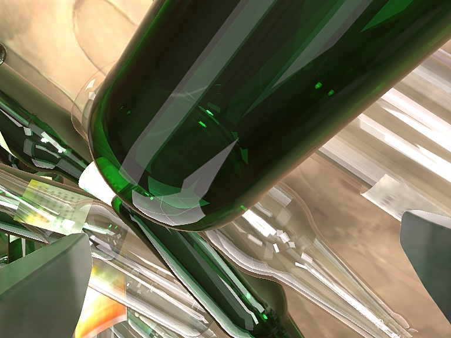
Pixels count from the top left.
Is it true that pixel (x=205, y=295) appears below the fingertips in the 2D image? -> yes
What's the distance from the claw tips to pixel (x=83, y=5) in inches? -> 9.7
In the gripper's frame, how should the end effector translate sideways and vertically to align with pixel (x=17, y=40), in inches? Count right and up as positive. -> -7.3, 2.2
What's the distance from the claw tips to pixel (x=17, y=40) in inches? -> 14.1
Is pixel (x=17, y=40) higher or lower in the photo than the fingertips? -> higher
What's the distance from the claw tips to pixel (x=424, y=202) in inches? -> 2.8
